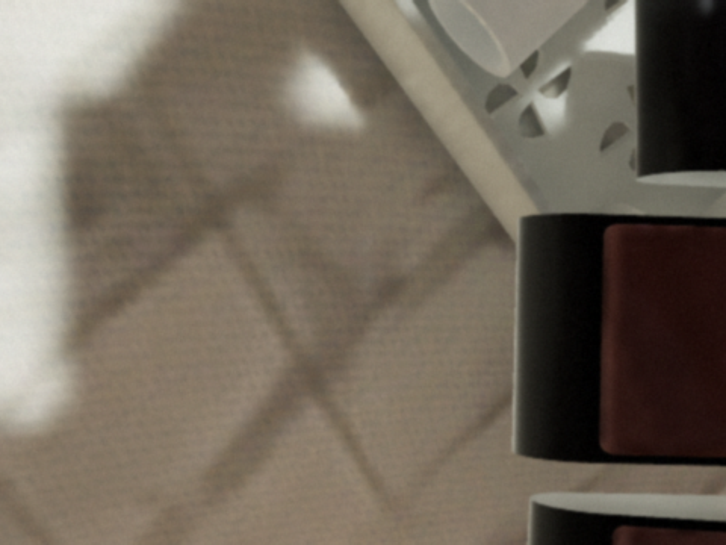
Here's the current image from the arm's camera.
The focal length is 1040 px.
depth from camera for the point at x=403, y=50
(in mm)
About 129 millimeters

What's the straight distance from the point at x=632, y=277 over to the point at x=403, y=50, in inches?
About 1.7 inches

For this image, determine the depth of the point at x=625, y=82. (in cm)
About 15.7 centimeters

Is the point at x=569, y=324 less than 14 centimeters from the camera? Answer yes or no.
Yes

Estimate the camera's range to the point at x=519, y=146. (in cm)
About 15.4 centimeters

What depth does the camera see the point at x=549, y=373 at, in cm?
About 10.9 centimeters

